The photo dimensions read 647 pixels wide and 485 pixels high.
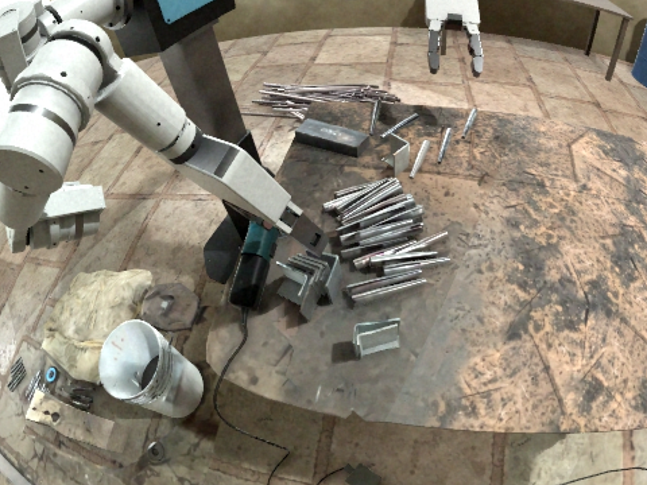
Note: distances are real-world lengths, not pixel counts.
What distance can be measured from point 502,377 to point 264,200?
1.641ft

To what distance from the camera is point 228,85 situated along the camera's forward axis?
0.94 metres

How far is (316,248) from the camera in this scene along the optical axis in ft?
1.78

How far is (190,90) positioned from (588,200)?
1.11 meters

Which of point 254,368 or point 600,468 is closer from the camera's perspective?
point 254,368

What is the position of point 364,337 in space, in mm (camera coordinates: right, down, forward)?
(67, 158, 570)

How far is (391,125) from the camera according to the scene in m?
1.01

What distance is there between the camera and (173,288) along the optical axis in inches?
65.80

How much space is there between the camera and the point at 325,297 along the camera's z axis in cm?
70.1

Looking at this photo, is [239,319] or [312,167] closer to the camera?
[239,319]

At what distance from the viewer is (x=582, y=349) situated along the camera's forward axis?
53.0 centimetres

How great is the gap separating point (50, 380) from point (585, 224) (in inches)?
97.54

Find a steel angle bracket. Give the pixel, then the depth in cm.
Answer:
(295, 283), 71.3 cm

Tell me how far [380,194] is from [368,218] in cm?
7.9

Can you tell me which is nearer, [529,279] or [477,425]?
[477,425]

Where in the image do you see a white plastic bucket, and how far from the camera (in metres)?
(154, 381), 1.055 metres

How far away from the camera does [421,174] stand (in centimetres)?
86.9

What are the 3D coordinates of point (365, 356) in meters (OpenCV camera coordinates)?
(0.075, 0.206, 0.613)

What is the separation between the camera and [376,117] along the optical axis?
1.02 metres
